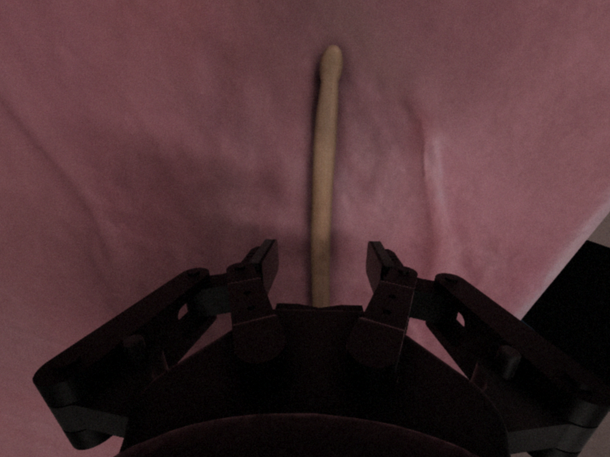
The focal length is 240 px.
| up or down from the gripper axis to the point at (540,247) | down |
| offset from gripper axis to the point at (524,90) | right: 13 cm / up: 10 cm |
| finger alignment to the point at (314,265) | left: 1 cm / down: 2 cm |
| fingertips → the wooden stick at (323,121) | 8 cm |
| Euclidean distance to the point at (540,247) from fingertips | 18 cm |
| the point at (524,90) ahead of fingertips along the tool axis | 5 cm |
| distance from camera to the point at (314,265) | 19 cm |
